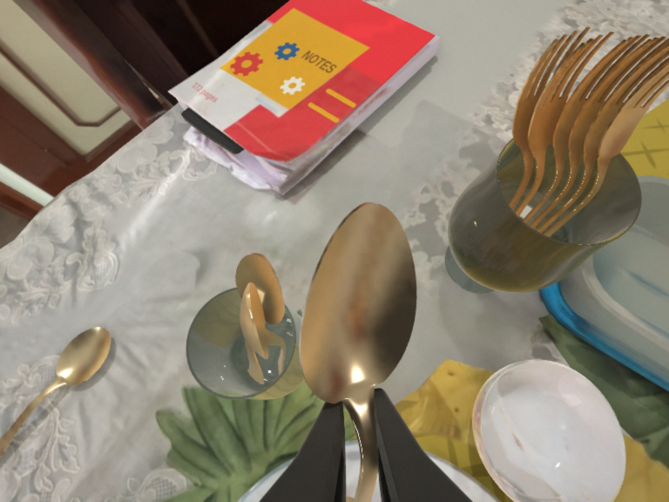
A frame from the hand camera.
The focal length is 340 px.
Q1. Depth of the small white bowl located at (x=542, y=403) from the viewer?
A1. Estimated at 27.0 centimetres.

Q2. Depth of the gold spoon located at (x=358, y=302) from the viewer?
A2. Estimated at 9.1 centimetres.

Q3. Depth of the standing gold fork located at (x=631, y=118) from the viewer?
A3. Estimated at 17.8 centimetres.

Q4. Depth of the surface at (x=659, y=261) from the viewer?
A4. Estimated at 29.4 centimetres.

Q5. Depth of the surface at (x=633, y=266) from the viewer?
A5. Estimated at 29.3 centimetres.

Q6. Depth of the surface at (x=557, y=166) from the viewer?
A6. Estimated at 20.0 centimetres.

